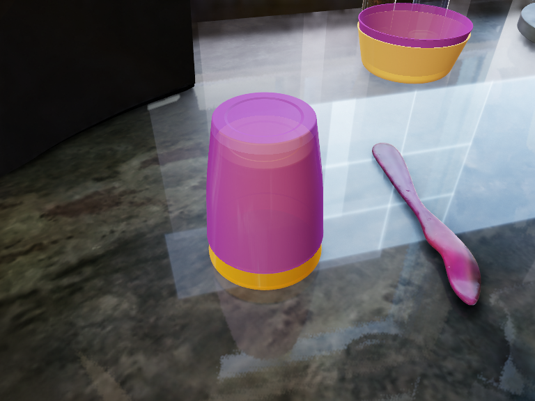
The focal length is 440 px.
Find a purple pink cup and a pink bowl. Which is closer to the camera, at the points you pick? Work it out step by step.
Purple pink cup: pixel (274, 227), depth: about 23.4 cm
Pink bowl: pixel (421, 17), depth: about 52.0 cm
Compare the depths: 23.4 < 52.0
Answer: purple pink cup
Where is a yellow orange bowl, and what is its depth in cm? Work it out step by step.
Location: (419, 72)
Edges: (360, 50), (456, 60)
Apparent span = sqrt((456 - 360)^2 + (60 - 50)^2) = 97 px
Actual span: about 10.1 cm
Distance = focal length * actual span / apparent span = 440 * 10.1 / 97 = 45.8 cm
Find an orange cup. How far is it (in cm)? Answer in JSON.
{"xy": [247, 279], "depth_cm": 26.0}
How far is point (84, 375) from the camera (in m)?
0.222
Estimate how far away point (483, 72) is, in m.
0.501
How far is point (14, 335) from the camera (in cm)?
24.0
